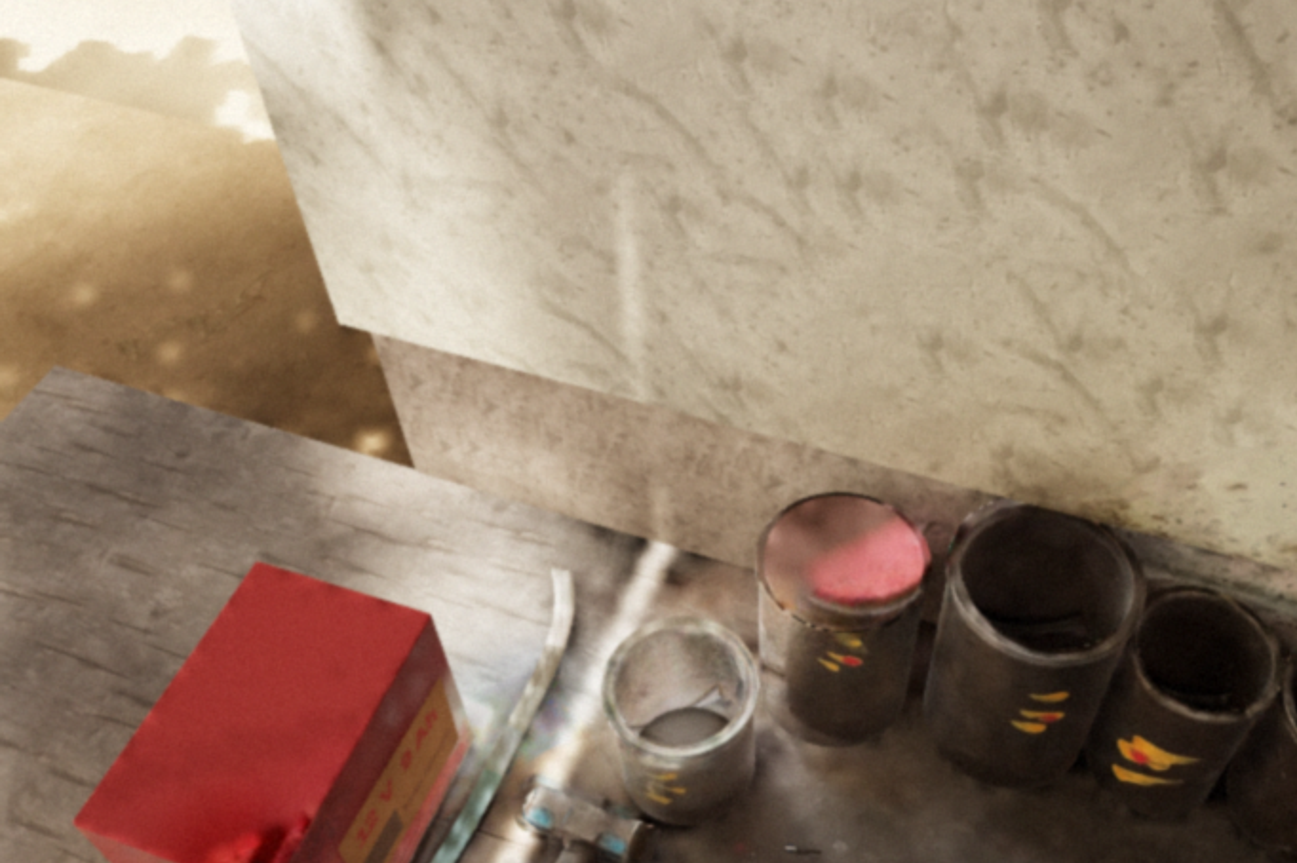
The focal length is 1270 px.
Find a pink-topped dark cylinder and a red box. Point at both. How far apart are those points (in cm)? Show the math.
Pink-topped dark cylinder: pixel (832, 575), depth ≈ 82.1 cm
Red box: pixel (316, 835), depth ≈ 73.5 cm
Difference across the image ≈ 33.6 cm
Depth difference = 82.1 − 73.5 = 8.6 cm
Straight-line distance = √(difference across the image² + depth difference²) = √(33.6² + 8.6²) = 34.7 cm
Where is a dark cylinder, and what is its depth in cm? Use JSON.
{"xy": [1043, 624], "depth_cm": 93.8}
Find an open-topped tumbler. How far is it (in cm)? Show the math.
Position in the image: (708, 664)
Edges: (679, 615), (679, 824)
Size in the image = 824 − 615 = 209 px
Physical size ≈ 14.9 cm
Depth = focal length × physical size ÷ size in the image = 1270 × 14.9 ÷ 209 = 90.5 cm
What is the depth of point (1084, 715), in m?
0.846
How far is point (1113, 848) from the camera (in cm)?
88.1
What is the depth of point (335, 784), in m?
0.742
